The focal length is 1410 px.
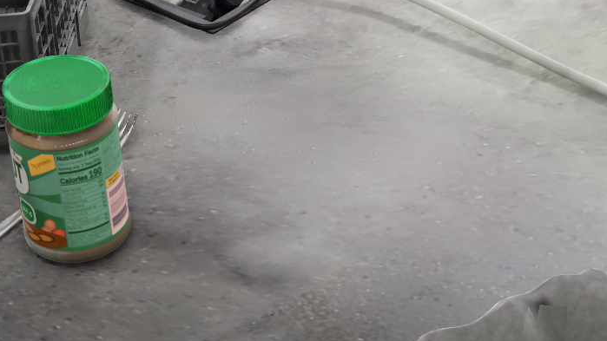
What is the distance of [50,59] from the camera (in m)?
0.949

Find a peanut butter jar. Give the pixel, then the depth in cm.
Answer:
(69, 197), 93.2 cm

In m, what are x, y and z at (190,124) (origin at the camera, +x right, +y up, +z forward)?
(-0.089, 0.036, 1.111)

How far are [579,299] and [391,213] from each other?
25.4 centimetres

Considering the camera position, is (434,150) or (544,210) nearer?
(544,210)

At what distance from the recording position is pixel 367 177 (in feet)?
3.425

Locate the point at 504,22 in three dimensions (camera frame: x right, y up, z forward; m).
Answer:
(0.174, 0.128, 1.230)

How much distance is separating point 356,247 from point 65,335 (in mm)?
209

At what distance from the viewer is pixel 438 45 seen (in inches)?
47.29

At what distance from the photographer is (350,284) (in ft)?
3.092

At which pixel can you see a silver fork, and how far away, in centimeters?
(4, 226), 100.0 centimeters

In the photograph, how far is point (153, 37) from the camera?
1.229 metres

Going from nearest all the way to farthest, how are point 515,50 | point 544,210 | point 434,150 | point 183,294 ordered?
point 183,294 < point 544,210 < point 434,150 < point 515,50

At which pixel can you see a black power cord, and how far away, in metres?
[193,24], 1.229 metres

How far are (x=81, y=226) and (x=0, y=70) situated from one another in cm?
21.6

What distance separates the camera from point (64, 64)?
94.4 centimetres

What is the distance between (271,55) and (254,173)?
0.176m

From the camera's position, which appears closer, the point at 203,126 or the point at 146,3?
the point at 203,126

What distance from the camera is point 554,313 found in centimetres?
76.8

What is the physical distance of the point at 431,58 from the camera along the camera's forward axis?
1.184 metres
